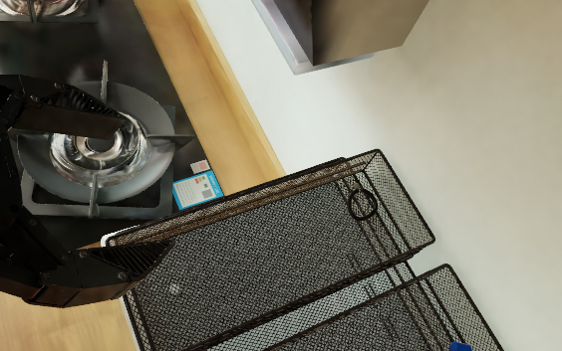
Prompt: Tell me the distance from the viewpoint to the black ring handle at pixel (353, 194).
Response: 502 mm

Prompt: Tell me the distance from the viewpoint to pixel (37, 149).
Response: 698 mm

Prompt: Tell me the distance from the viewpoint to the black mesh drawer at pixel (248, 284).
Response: 434 mm

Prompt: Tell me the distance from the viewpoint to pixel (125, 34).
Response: 900 mm

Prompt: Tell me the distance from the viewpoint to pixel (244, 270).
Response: 440 mm

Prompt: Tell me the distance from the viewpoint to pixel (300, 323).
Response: 475 mm

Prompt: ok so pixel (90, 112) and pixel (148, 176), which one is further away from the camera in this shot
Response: Pixel (148, 176)

